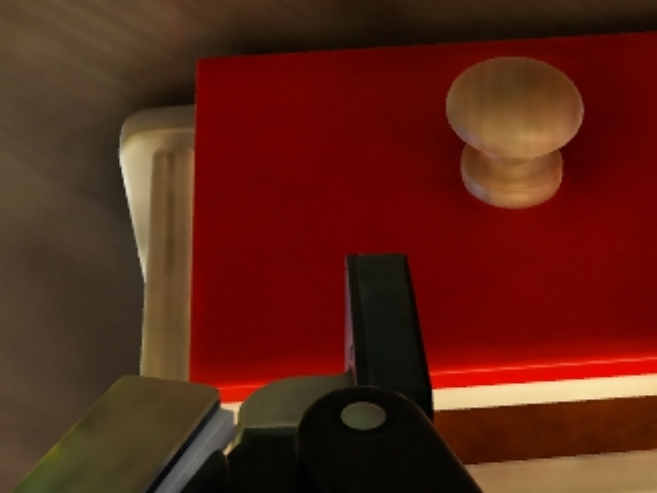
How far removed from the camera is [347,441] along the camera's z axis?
121 millimetres

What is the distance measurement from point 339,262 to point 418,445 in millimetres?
111

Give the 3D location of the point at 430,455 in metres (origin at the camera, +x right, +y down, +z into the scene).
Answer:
(0.009, 0.018, 0.118)

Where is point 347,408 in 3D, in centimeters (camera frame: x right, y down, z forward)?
(0.2, 1.5, 12.5)

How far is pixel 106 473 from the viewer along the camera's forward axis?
109mm

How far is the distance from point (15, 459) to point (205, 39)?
15.6 cm

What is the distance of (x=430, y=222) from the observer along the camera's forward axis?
236mm

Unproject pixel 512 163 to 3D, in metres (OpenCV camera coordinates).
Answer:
(0.032, -0.014, 0.234)

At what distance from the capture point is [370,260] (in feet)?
0.535

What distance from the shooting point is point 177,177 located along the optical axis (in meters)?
0.283

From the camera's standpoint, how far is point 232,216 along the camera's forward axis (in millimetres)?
240

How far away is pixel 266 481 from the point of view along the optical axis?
0.126 m

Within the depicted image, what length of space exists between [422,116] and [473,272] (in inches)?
1.69

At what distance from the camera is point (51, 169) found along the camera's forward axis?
0.307m

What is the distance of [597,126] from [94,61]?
10.6 centimetres

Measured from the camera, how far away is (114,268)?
33.1cm
